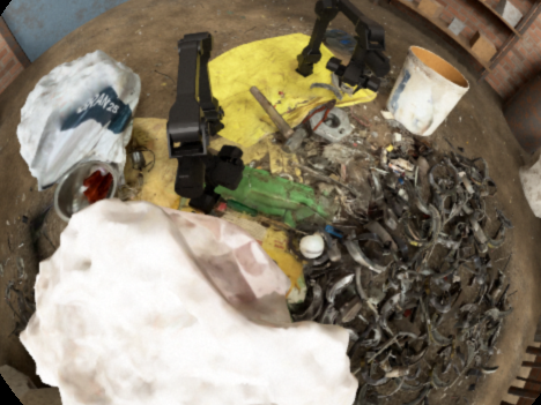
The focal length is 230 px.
Need depth of pixel x=111, y=344 from the camera.
0.256 metres

Please give distance of the grey plate seen at x=328, y=135 from the white sack seen at x=63, y=126.
0.905 metres

Compute the depth of the white sack seen at x=63, y=126 in camera coordinates.
0.466 metres

What's the depth to the small white rounded knob seen at x=306, y=245?
0.637 metres

Tell me the distance from the viewpoint to the white plastic drum seen at x=428, y=75.
0.616 metres

